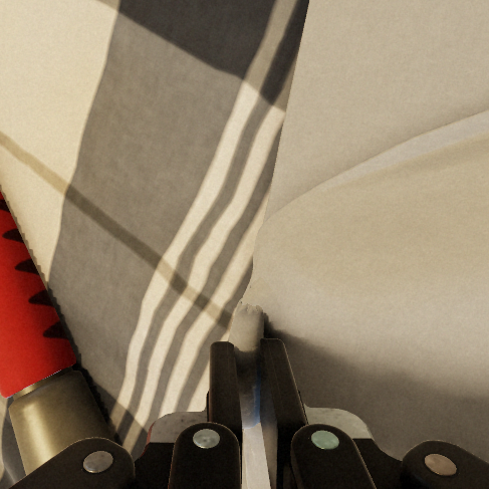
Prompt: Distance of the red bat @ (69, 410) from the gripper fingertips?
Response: The Euclidean distance from the gripper fingertips to the red bat is 11.4 cm.

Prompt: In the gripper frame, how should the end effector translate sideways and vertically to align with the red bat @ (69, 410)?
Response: Aligning the claw with the red bat @ (69, 410) in the tool frame takes 7.1 cm to the left and 5.8 cm down.

